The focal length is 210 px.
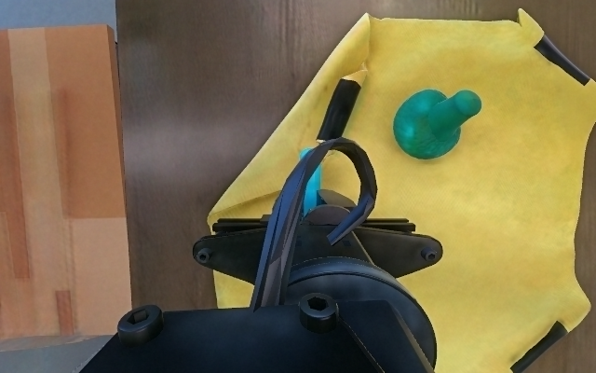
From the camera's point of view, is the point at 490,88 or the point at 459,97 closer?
the point at 459,97

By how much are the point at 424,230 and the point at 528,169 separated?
9.5cm

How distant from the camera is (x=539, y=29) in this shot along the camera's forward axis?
0.513 ft

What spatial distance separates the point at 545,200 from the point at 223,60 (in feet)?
0.928

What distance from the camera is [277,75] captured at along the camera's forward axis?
0.577 feet

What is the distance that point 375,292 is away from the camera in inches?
1.58

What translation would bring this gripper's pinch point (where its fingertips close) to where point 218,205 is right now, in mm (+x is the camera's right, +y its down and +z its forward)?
(-72, 1, 21)

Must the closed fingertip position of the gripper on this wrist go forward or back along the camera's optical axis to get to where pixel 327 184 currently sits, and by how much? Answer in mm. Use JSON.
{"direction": "forward", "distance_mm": 24}

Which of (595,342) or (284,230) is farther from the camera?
(595,342)

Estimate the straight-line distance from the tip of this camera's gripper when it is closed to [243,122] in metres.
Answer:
0.090

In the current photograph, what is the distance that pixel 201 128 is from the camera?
0.179 metres

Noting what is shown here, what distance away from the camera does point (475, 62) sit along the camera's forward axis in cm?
16.8

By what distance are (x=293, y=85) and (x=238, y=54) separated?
0.052 metres

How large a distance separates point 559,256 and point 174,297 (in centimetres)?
31.7

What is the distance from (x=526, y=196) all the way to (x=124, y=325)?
0.250 m

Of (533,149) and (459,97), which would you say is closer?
(459,97)

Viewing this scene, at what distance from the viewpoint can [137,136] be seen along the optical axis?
18.1cm

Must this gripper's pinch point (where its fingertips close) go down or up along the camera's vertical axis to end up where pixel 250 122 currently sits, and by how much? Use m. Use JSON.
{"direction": "up", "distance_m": 0.067}

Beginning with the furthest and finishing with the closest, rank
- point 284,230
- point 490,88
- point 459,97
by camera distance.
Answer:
1. point 490,88
2. point 459,97
3. point 284,230

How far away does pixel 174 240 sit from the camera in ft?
0.599

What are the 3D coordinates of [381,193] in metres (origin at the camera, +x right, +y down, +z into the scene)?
(0.068, 0.006, 0.174)

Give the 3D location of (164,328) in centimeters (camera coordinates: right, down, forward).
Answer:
(-1.8, 1.9, 2.9)

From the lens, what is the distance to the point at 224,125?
17.8 cm

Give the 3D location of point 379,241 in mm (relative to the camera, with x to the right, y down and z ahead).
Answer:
(33, 22, 87)

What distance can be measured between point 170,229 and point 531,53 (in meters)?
0.310

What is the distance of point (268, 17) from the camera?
0.573 feet

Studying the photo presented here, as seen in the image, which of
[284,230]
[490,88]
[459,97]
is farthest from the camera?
[490,88]
